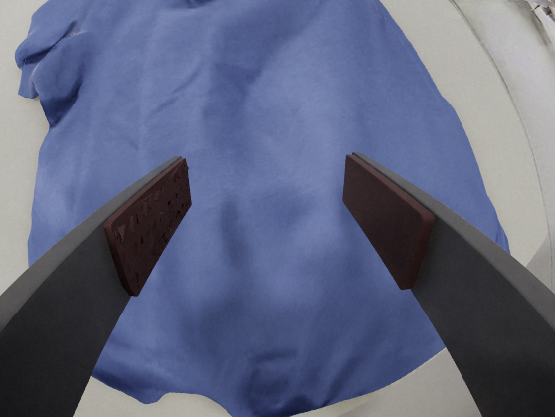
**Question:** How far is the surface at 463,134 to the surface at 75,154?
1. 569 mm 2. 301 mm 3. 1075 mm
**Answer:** 2.

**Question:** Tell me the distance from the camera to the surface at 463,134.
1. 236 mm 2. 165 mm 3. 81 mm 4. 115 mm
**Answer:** 2.

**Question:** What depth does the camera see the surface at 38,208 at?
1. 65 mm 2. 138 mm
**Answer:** 2.

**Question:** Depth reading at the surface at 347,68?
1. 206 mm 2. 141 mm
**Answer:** 2.

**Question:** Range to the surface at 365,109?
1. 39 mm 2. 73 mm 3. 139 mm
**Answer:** 3.

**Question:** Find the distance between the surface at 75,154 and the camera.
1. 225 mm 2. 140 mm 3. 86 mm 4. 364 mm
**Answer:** 2.

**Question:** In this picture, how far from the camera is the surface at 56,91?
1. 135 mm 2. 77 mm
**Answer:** 1.

